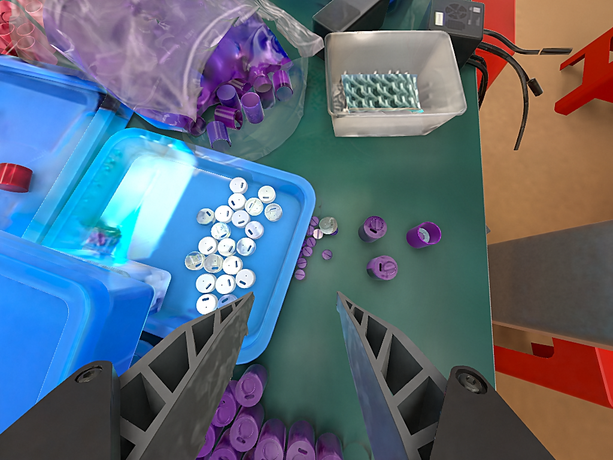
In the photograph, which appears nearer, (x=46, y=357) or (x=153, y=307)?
(x=46, y=357)

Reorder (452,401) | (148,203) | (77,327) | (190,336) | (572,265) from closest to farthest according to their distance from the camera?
(452,401)
(190,336)
(77,327)
(572,265)
(148,203)

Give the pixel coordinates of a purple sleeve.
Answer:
(228,120)

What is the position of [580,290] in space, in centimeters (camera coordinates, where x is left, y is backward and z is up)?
(-27.5, -20.6, -6.1)

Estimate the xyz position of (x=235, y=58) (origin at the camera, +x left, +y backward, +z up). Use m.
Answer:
(0.101, -0.292, 0.243)

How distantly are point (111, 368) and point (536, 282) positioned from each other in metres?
0.381

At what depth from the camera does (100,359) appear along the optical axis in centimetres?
13.4

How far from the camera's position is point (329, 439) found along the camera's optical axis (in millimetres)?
211

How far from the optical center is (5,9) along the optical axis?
0.340 m

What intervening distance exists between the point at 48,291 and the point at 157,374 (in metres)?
0.106

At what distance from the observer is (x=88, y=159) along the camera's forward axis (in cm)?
27.2

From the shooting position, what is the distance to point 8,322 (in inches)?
7.04

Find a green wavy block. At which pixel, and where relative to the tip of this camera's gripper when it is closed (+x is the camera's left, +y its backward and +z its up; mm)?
(378, 91), offset (-113, -191, 247)

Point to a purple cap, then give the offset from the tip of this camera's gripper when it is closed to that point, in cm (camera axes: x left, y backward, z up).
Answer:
[415,236], offset (-13.7, -13.5, 3.3)

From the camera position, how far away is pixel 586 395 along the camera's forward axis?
1.549ft

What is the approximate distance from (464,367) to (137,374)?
0.085m

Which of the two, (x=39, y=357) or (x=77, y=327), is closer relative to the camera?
(x=77, y=327)

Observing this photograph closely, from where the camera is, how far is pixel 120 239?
27.2 cm

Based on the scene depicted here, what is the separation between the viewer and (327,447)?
0.203 metres

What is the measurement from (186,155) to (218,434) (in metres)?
0.324
